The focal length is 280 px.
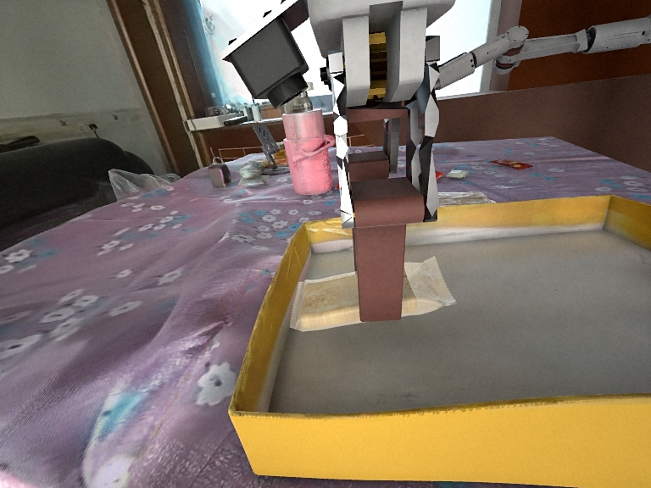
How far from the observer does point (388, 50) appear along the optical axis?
91mm

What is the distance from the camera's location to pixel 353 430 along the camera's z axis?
0.103 meters

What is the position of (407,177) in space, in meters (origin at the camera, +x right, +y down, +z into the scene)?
(0.033, -0.027, 0.110)

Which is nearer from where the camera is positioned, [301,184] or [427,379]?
[427,379]

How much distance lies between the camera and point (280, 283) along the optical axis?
0.210m

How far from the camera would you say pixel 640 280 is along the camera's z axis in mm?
209

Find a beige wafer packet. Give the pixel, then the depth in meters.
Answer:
[325,302], 0.159 meters

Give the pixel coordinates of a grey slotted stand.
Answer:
(265,144)

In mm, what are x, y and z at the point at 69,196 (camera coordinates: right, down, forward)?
(-1095, -205, 1180)

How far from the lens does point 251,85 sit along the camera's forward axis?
0.105 m

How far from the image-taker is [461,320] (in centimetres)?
19.4

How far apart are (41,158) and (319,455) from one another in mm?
1630

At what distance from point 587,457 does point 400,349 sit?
0.090 m

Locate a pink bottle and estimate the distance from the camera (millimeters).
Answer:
(314,141), 478 millimeters

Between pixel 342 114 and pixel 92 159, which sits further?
pixel 92 159

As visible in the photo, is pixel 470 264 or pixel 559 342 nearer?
pixel 559 342

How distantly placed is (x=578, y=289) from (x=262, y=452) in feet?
0.797

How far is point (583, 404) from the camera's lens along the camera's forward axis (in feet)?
0.307

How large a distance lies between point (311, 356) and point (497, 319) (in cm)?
13.0

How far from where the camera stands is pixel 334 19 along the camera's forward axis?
74 mm
